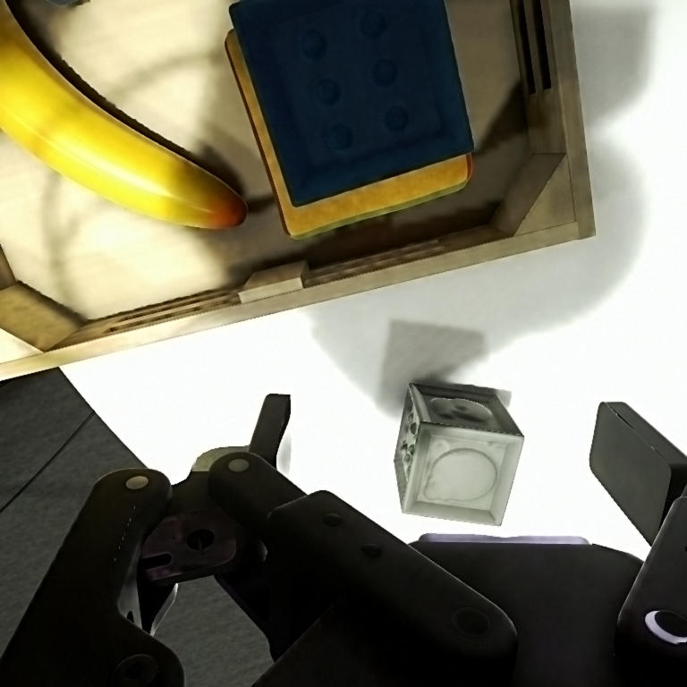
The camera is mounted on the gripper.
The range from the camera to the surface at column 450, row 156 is six inches.
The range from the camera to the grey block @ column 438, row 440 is eleven inches.
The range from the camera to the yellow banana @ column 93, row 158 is ten inches.
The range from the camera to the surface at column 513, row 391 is thirteen inches.
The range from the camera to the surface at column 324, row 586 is four inches.
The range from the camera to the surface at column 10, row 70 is ten inches.
